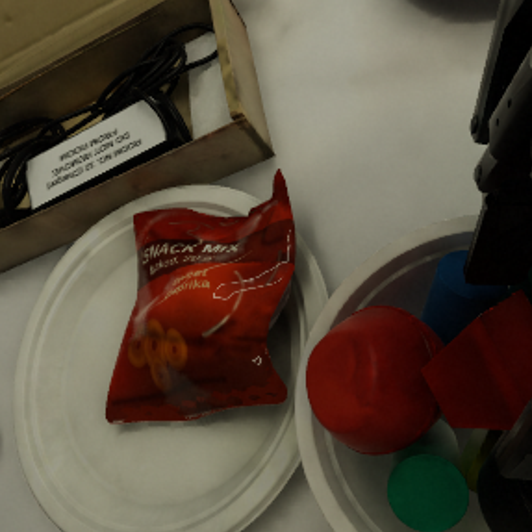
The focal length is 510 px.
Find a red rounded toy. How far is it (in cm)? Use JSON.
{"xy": [349, 390], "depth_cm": 18.8}
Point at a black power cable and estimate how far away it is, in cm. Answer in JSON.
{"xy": [0, 217], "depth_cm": 36.2}
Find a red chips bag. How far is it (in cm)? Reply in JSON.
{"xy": [230, 266], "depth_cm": 26.1}
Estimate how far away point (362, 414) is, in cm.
18.2
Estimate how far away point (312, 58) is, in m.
0.346
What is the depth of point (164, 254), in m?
0.295
